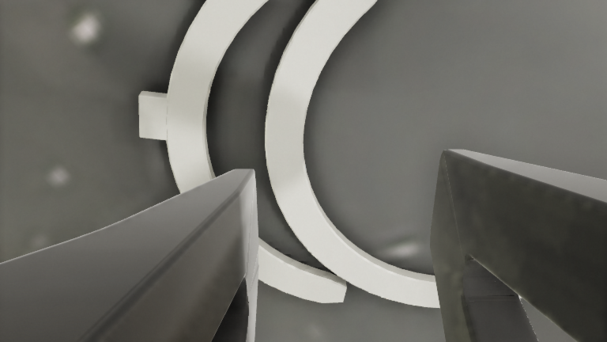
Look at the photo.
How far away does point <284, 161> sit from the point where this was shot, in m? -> 0.095 metres.
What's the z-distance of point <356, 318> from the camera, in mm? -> 116 millimetres.
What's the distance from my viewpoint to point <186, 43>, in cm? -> 8.5 centimetres.
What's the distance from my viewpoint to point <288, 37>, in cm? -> 8.8 centimetres.
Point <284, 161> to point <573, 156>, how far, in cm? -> 5.1 centimetres.
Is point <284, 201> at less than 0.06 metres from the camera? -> No.
